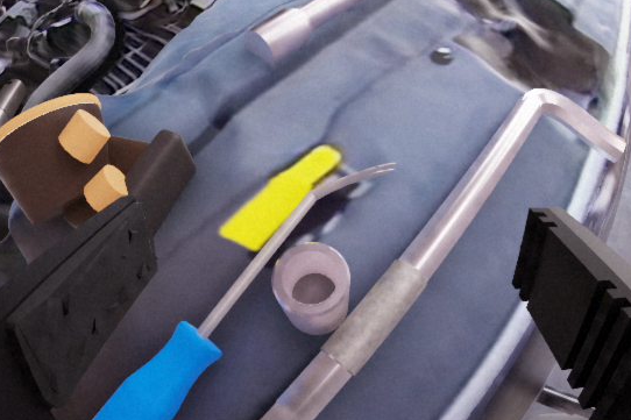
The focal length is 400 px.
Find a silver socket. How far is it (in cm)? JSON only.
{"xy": [296, 287], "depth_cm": 14.1}
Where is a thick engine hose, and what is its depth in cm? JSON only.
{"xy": [65, 85], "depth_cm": 29.5}
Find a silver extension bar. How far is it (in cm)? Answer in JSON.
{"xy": [321, 8], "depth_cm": 19.6}
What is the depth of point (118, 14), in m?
0.354
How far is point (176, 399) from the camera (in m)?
0.123
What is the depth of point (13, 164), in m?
0.106
